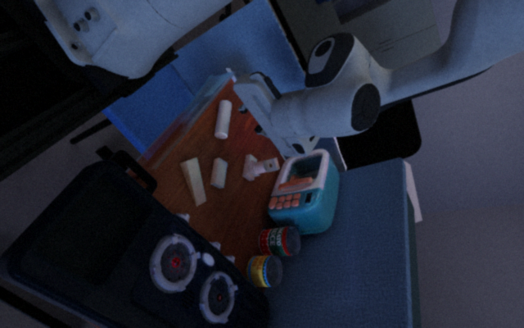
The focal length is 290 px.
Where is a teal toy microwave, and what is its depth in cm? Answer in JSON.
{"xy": [308, 185], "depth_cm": 74.0}
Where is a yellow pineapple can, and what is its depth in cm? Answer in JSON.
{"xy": [269, 276], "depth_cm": 64.2}
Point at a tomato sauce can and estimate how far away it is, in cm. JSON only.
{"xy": [282, 245], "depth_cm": 67.3}
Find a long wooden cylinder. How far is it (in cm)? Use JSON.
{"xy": [226, 115], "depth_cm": 66.8}
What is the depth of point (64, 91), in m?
0.46
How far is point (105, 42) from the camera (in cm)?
39.3
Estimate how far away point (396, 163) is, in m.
0.78
